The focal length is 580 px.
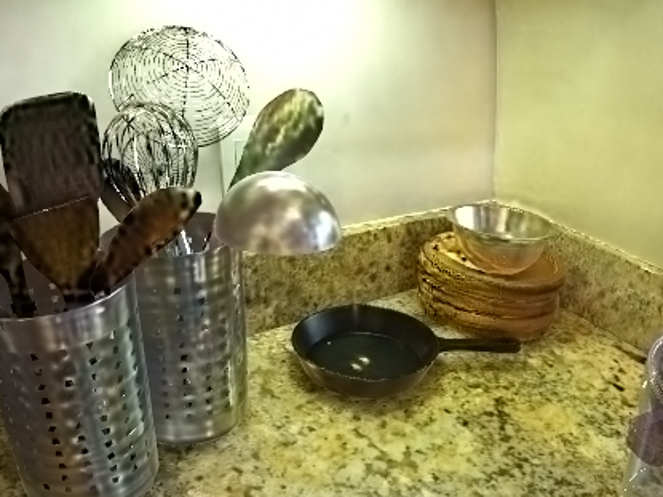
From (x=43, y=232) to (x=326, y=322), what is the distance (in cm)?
37.3

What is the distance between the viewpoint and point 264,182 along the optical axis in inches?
14.64

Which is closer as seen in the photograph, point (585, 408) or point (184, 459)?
point (184, 459)

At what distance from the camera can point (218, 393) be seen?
47.2 centimetres

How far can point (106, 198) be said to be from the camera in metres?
0.45

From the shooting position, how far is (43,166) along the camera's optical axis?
385 millimetres

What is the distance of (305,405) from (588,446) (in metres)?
0.28

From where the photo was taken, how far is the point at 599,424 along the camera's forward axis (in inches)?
21.26

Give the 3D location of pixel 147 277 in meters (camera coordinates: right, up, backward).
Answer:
(-0.136, -0.020, -0.417)

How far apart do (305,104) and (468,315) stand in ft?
1.05

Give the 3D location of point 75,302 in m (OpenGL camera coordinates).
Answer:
(-0.179, -0.036, -0.380)

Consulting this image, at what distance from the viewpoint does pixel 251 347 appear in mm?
650

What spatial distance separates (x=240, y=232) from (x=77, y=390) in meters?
0.15

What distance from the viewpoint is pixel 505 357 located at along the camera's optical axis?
25.77 inches

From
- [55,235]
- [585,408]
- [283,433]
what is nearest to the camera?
[55,235]

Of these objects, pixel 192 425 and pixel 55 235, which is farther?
pixel 192 425

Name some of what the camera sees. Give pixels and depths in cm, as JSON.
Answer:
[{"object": "spatula", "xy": [75, 235], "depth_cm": 37.1}, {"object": "steel utensil holder", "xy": [106, 478], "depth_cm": 37.4}]

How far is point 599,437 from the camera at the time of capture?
0.52 m
